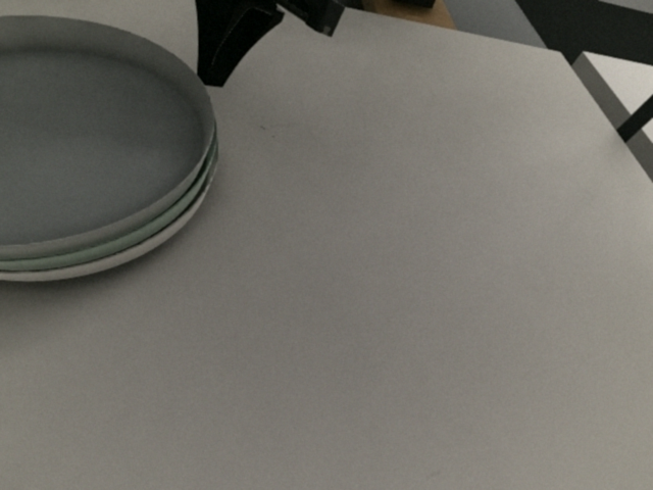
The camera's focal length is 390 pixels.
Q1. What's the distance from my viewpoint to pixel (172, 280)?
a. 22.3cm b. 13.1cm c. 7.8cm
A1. a. 22.3cm

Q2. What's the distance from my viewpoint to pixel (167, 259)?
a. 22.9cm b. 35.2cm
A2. a. 22.9cm

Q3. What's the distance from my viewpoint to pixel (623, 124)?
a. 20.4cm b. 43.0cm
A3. b. 43.0cm

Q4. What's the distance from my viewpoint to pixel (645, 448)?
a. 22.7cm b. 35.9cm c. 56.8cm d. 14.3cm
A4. a. 22.7cm

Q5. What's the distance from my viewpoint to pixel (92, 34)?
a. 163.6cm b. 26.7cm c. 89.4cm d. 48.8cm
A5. b. 26.7cm

